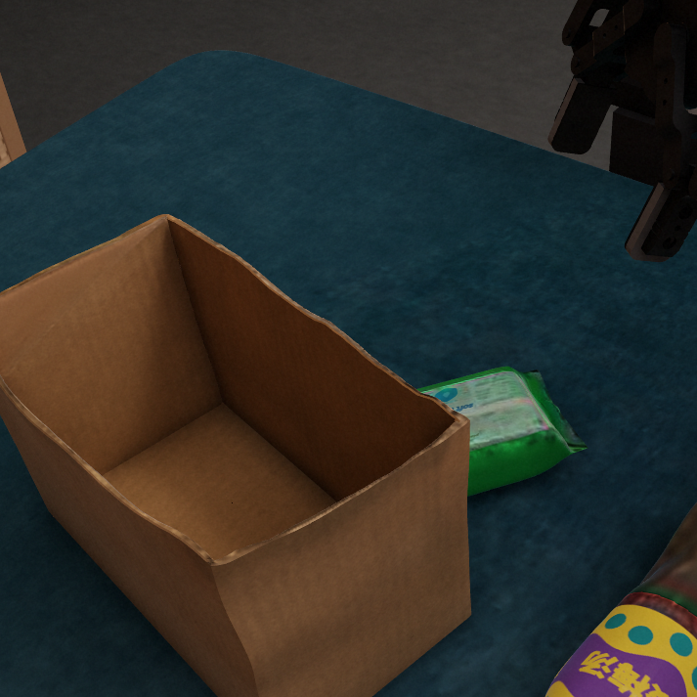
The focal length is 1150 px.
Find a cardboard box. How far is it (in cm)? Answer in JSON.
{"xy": [148, 439], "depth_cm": 74.0}
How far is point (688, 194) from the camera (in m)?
0.48
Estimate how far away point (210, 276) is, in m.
0.67
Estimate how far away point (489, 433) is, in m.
0.68
